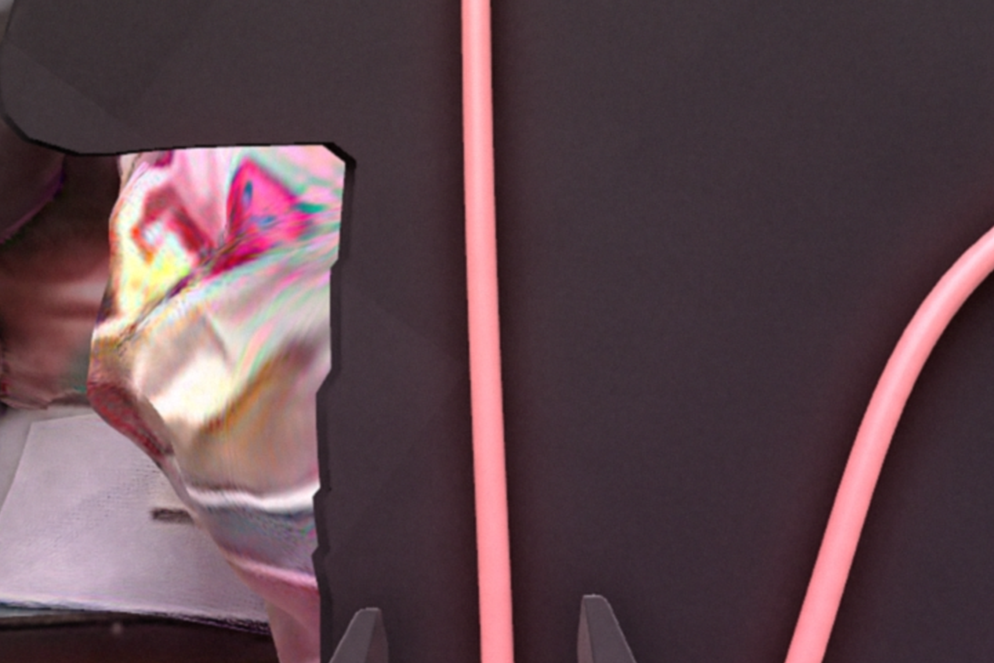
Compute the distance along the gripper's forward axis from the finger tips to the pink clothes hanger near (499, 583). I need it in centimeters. 1.0 centimeters.
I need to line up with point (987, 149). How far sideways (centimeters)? 9.6 centimeters right.
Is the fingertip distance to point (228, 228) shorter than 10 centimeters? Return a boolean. False
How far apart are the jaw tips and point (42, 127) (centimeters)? 13.1 centimeters.
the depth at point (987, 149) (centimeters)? 14.4 centimeters.
